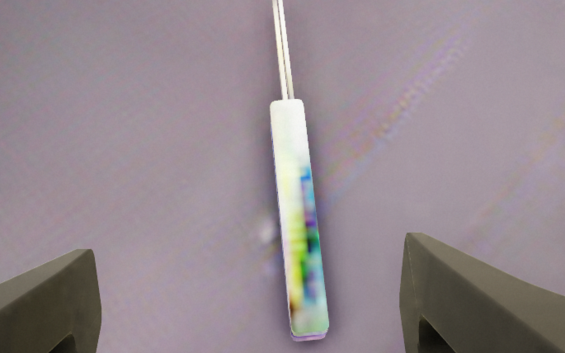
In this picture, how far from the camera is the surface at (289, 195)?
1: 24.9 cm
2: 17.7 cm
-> 2
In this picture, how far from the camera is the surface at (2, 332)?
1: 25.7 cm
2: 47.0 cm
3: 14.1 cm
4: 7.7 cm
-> 4
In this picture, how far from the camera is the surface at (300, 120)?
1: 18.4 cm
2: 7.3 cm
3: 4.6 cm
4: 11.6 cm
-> 1
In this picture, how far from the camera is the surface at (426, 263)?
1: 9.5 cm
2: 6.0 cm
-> 1
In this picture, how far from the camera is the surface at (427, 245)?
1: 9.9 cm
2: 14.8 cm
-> 1
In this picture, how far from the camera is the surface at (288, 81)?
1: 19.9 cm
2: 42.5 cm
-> 1
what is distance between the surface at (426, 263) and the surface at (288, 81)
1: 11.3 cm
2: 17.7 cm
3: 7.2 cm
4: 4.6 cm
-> 1
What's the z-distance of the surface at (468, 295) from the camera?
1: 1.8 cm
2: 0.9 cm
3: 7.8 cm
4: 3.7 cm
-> 3
